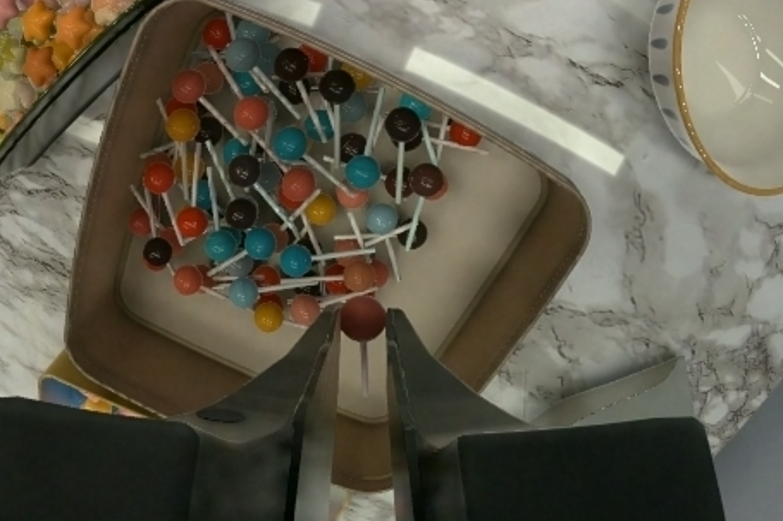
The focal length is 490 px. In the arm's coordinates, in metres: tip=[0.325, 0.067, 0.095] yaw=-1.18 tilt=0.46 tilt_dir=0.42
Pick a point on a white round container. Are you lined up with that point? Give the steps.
White round container: at (747, 38)
Where the gripper would land: (371, 197)
Offset right in the picture ≈ 0.189 m
Offset up in the picture ≈ 0.097 m
Picture right, in the arm's axes = (cos(yaw), sin(yaw)) = (cos(-1.18), sin(-1.18)) = (0.381, -0.925)
Picture up, in the arm's axes = (-sin(yaw), cos(yaw)) = (0.925, 0.381)
Move = offset right × picture right + offset up × picture up = 0.189 × (0.381, -0.925) + 0.097 × (0.925, 0.381) = (0.162, -0.138) m
Target = tip + move = (0.325, 0.067) + (0.162, -0.138) = (0.487, -0.071) m
Distance to move = √(0.162² + (-0.138)²) = 0.213 m
Lined up (within 0.02 m)? 0.213 ≥ 0.02, so no
